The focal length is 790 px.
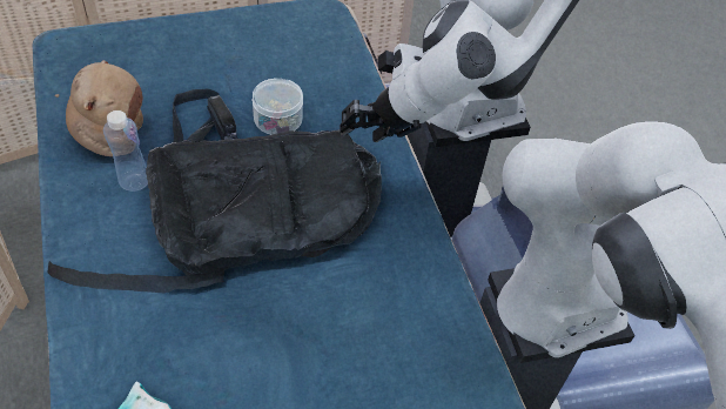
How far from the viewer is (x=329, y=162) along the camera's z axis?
59.27 inches

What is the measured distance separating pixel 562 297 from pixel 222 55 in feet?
3.072

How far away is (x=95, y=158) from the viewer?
1.544 metres

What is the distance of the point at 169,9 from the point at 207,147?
901mm

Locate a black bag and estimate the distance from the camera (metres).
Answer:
[270, 220], 1.399 metres

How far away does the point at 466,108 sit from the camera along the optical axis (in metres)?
1.581

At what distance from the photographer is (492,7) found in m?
1.329

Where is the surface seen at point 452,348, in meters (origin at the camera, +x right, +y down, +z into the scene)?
(0.151, 0.242, 1.331)

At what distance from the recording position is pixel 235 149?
152.1 centimetres

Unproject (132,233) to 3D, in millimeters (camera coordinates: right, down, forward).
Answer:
(-419, 52, 1437)

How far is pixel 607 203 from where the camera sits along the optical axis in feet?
2.942

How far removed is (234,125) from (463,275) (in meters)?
0.533

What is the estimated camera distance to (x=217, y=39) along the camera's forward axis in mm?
1789

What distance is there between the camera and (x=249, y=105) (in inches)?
65.50

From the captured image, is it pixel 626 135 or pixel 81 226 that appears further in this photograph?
pixel 81 226

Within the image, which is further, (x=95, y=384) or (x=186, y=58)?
(x=186, y=58)

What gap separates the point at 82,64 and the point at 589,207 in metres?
1.185

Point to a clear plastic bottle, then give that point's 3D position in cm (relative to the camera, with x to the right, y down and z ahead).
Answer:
(127, 139), at (-41.3, -11.4, 139.0)

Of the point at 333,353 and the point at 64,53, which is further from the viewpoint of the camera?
the point at 64,53
